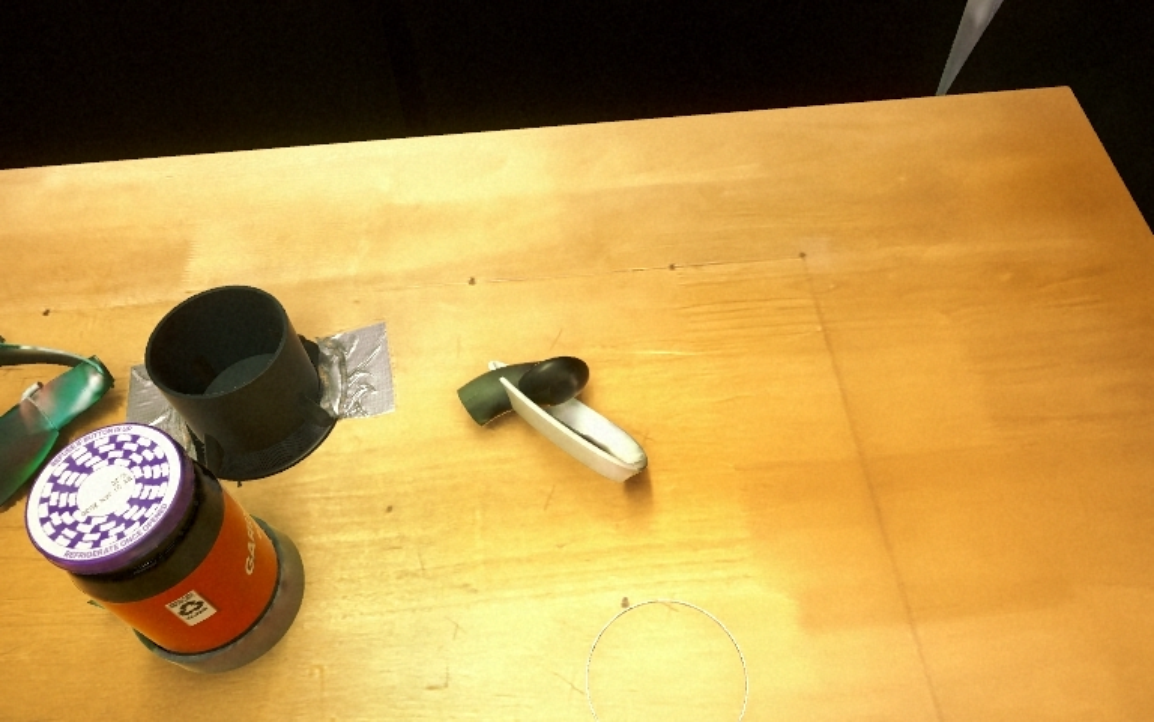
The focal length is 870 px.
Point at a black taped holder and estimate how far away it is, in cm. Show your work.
Pixel: (256, 403)
Opposite edges: (144, 359), (362, 418)
Apparent span = √((362 - 144)² + (418 - 359)²) = 226 px
Actual span ≈ 12.4 cm
Distance from the camera = focal length × actual span / apparent span = 870 × 12.4 / 226 = 47.7 cm
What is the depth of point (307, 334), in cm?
57.1
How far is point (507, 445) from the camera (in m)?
0.515
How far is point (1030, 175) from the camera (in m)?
0.613
